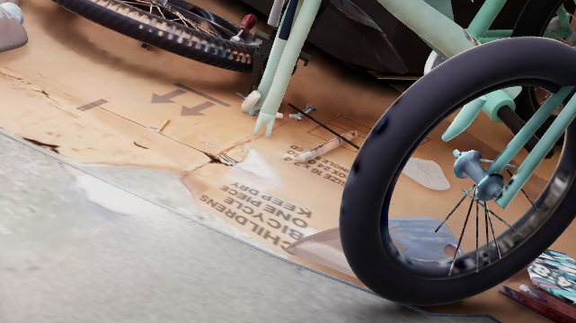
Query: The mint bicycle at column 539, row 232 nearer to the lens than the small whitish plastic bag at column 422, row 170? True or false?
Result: True.
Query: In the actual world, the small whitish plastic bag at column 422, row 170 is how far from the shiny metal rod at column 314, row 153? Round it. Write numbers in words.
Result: Twenty centimetres.
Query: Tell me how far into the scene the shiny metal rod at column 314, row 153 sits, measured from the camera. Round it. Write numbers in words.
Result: Two hundred eighty-nine centimetres.
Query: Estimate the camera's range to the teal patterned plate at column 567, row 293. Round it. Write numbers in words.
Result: Two hundred sixty-one centimetres.
